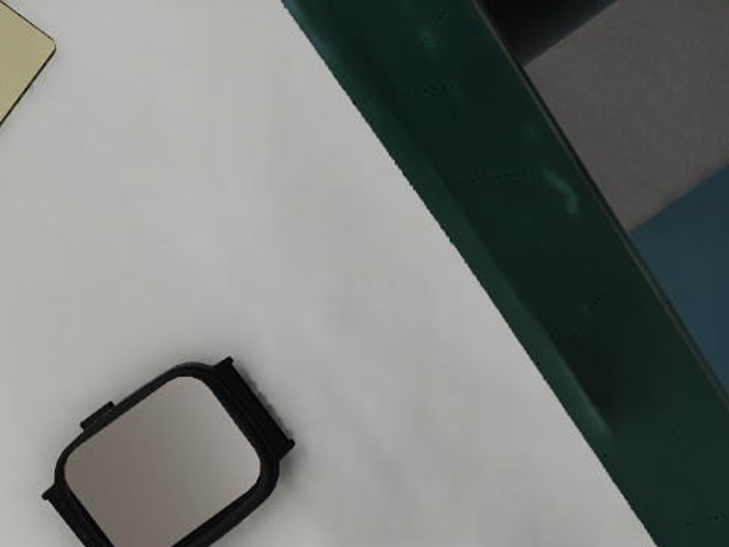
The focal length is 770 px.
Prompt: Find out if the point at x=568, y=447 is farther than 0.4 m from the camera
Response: Nope.

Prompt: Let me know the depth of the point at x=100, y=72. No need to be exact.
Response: Approx. 0.19 m.

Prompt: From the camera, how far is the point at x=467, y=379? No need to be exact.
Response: Approx. 0.21 m.

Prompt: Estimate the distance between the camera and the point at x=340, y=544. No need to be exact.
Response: Approx. 0.21 m.

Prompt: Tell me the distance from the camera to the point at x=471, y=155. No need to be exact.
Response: Approx. 0.21 m.

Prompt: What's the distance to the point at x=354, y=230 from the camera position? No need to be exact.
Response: Approx. 0.20 m.

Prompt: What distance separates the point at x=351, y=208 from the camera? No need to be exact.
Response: Approx. 0.20 m.

